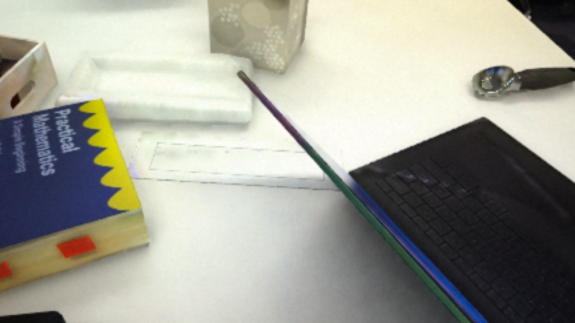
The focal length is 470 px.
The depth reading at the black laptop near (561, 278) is 43 cm.
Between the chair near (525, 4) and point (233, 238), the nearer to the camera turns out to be point (233, 238).
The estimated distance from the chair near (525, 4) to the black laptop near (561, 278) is 248 cm.
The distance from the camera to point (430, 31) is 80 cm.
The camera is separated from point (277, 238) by 46 cm.
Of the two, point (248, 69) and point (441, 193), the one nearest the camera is point (441, 193).
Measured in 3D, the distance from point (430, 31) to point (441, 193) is 40 cm.
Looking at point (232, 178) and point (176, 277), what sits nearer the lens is point (176, 277).
